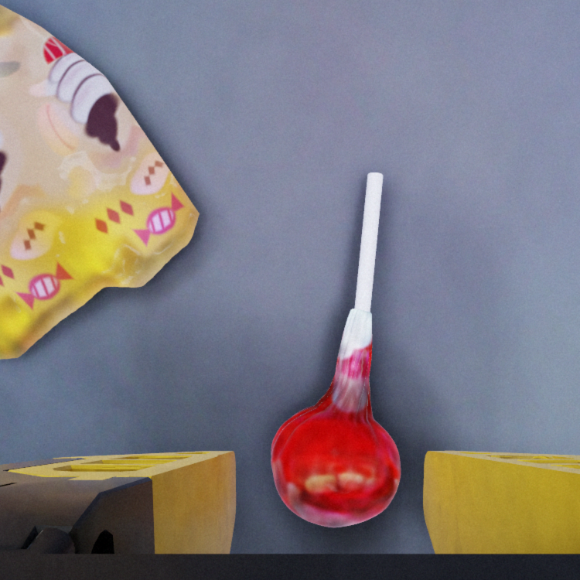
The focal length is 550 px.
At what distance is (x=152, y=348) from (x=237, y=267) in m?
0.028

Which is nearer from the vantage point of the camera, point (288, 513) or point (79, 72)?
point (79, 72)

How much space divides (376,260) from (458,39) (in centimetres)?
5.3

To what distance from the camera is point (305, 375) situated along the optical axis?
13.5 centimetres

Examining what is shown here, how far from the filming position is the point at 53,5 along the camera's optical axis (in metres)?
0.124

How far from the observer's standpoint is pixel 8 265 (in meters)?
0.126

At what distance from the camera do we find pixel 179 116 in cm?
12.7

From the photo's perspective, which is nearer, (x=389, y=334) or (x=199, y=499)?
(x=199, y=499)

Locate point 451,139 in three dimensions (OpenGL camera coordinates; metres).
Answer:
(0.037, 0.035, -0.127)

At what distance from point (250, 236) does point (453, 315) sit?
0.052 m

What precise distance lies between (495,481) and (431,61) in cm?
9.1

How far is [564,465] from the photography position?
7.2 cm

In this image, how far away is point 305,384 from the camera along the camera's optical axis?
13.5 cm

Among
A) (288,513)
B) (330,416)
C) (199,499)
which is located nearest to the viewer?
(199,499)

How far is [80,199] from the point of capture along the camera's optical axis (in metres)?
0.122

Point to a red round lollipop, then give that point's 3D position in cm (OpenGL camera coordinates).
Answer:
[309,462], at (0.4, -3.4, -11.1)

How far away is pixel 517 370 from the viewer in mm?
134

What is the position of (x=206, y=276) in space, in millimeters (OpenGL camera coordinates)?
(-20, 3, -132)
